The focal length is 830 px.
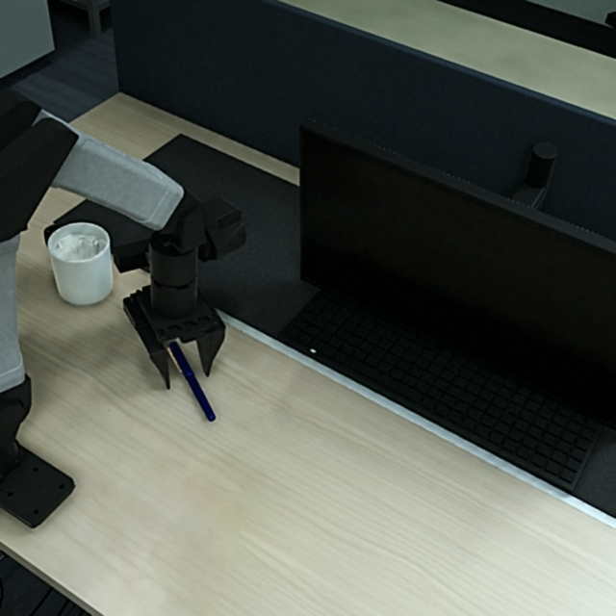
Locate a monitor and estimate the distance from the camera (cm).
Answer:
(499, 260), 96.9 cm

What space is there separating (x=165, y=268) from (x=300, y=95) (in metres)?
0.510

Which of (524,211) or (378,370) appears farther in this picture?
(378,370)

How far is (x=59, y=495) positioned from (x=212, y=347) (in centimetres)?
26.0

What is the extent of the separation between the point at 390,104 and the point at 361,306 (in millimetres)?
327

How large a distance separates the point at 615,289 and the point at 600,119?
314 mm

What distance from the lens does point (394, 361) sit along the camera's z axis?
44.22 inches

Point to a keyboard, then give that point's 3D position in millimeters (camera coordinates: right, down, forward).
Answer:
(525,434), at (278, 162, 1056)

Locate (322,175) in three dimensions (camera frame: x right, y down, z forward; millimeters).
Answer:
(19, -166, 1037)

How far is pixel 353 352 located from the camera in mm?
1134

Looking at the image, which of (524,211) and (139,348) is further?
(139,348)

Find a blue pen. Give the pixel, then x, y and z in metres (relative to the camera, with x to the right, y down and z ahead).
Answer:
(192, 379), at (-0.151, 0.094, 1.084)

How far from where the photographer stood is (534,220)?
89.9 centimetres

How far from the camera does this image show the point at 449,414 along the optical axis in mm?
1065

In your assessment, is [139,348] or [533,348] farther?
[139,348]

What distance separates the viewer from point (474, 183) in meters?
1.273

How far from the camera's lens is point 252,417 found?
1063mm

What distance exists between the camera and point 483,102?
1182 millimetres

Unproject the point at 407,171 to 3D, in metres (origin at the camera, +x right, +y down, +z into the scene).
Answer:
(0.115, -0.157, 0.953)

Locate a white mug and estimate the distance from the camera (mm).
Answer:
(96, 282), 1156 mm

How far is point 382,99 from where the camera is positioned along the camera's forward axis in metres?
1.273
